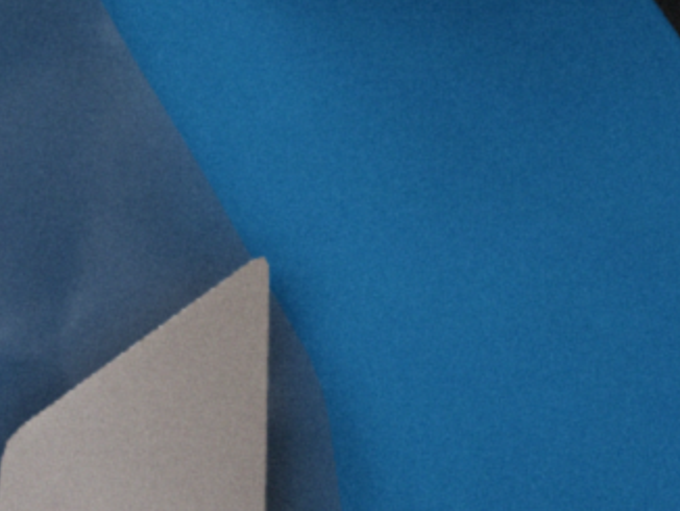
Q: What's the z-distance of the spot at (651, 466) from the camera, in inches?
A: 5.0 in.
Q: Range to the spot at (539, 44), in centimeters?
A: 13.7 cm.
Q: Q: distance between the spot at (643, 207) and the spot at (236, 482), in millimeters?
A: 38 mm.
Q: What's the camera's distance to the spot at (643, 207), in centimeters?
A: 13.3 cm.
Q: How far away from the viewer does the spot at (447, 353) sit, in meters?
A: 0.129 m.
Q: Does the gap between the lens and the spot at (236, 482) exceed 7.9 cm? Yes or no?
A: Yes.
